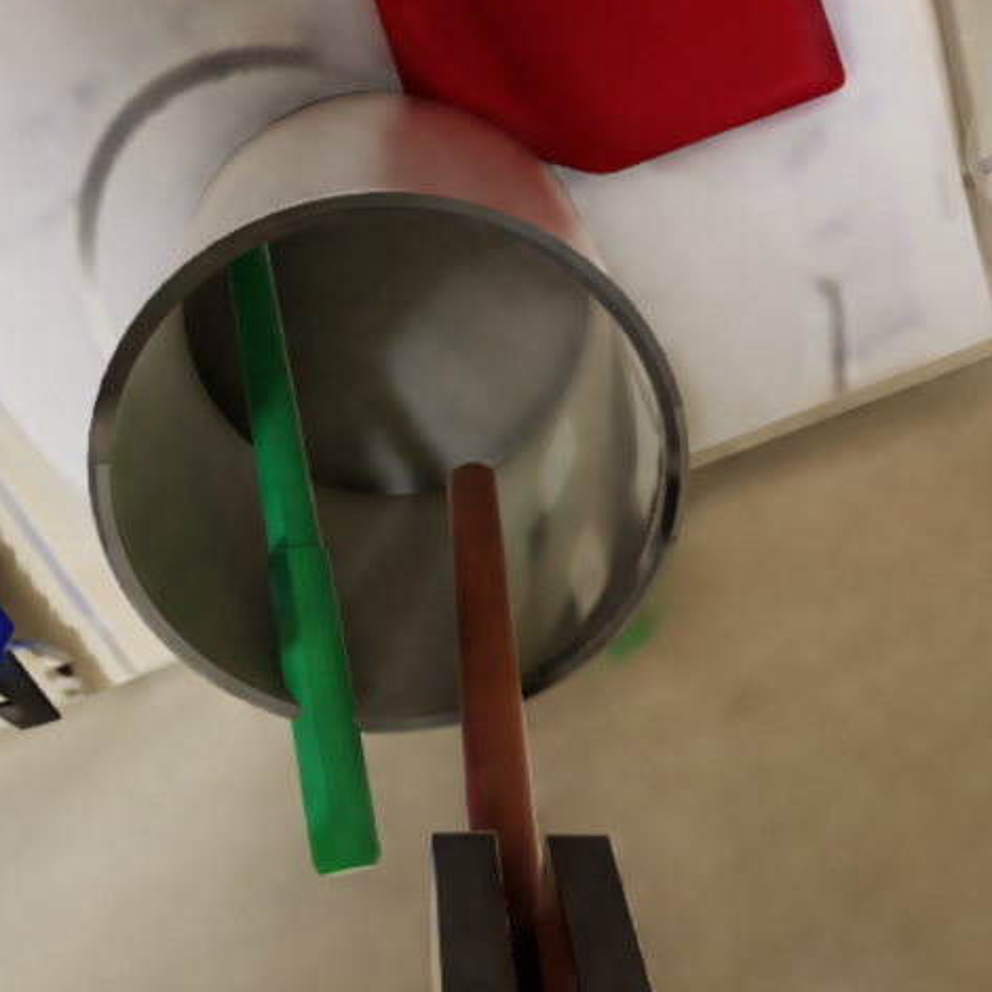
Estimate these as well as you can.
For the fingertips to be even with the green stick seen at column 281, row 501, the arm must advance 2.9 inches.
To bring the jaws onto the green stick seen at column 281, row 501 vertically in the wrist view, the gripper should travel 0.5 inches up.
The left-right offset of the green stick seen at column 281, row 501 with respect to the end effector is 1.3 inches left.
